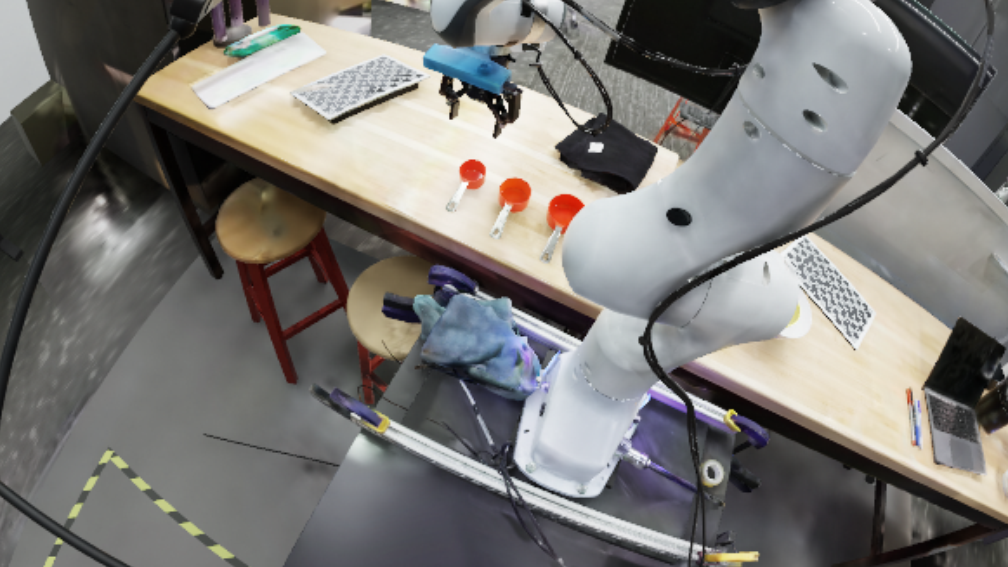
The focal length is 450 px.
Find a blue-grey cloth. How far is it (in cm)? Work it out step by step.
Pixel: (488, 330)
Opposite edges: (419, 336), (534, 352)
Span in the image = √((534 - 419)² + (352 - 336)²) = 116 px
Actual span ≈ 18.8 cm
Depth = focal length · actual span / span in the image = 450 · 18.8 / 116 = 72.9 cm
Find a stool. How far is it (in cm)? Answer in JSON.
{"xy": [278, 233], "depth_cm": 107.9}
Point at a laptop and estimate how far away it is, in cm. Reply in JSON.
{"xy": [960, 382], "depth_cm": 83.9}
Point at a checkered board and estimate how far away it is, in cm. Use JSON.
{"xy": [337, 106], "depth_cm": 90.9}
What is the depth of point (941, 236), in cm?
103.0
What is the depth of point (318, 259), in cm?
150.2
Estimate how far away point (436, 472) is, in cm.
60.6
